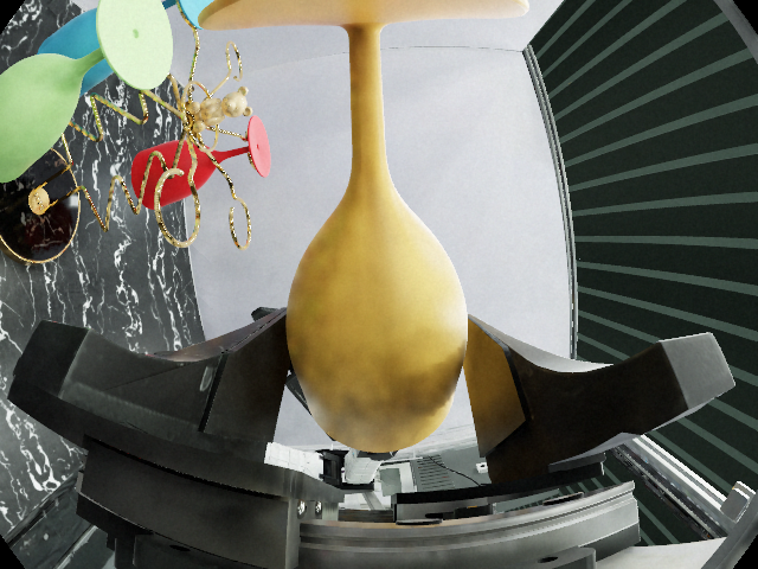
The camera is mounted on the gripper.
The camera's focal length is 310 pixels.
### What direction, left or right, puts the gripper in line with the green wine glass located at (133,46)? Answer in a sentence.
To grasp the green wine glass located at (133,46), the jaws have to slide left.

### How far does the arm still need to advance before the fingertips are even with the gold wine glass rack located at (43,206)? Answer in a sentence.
Projected onto the approach axis, the distance from the fingertips to the gold wine glass rack located at (43,206) comes to 4.9 in.

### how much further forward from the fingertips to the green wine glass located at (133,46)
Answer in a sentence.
For the fingertips to be even with the green wine glass located at (133,46), the arm must advance 2.9 in.

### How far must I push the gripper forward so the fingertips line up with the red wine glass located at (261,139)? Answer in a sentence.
The axial distance from the jaws to the red wine glass located at (261,139) is 10.3 in.

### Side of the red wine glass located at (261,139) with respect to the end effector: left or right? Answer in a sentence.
The lateral correction needed for the red wine glass located at (261,139) is to the left.

